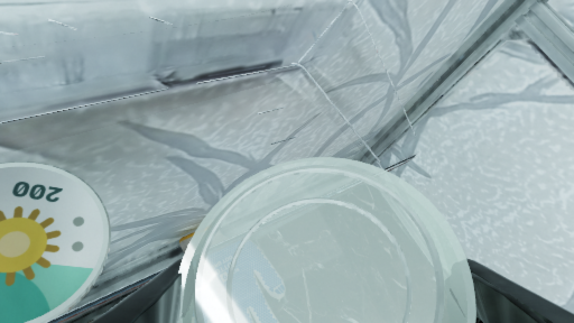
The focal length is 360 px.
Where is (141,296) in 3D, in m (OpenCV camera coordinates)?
(-0.029, 0.027, 0.072)

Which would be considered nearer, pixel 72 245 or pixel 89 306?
pixel 89 306

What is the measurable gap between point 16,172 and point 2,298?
0.060 metres

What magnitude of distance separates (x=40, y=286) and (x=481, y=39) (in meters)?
0.543

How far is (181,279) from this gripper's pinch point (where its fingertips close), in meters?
0.036

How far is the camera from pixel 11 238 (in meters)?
0.168

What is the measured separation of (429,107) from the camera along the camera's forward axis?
0.594 metres

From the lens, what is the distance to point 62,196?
18.4 cm

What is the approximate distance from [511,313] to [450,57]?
52.3cm

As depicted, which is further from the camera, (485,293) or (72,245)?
(72,245)

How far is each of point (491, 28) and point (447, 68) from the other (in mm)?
75

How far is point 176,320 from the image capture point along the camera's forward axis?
3.08 inches

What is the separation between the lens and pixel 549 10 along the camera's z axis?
0.414m

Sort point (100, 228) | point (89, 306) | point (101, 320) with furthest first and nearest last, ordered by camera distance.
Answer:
1. point (100, 228)
2. point (89, 306)
3. point (101, 320)

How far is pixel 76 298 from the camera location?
16.9 centimetres

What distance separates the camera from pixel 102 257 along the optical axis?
0.593ft

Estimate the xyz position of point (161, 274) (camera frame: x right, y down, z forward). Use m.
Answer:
(-0.030, 0.027, 0.085)

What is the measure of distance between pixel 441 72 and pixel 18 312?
0.553 m

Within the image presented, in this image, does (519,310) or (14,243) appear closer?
(519,310)

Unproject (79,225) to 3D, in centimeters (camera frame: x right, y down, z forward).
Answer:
(-10.5, 3.3, 18.2)

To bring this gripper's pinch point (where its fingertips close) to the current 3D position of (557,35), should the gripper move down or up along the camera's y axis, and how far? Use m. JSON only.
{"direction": "up", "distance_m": 0.176}

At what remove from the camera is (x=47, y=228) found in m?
0.176

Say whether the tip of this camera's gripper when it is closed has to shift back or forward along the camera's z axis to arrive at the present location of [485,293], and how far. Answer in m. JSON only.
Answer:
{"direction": "back", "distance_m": 0.018}

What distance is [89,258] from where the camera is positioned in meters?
0.178

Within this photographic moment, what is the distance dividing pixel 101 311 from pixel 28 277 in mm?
402

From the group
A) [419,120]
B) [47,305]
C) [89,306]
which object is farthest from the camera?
[419,120]

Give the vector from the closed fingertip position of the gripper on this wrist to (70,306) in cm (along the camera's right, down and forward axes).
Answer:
(-11.0, 3.5, 7.1)
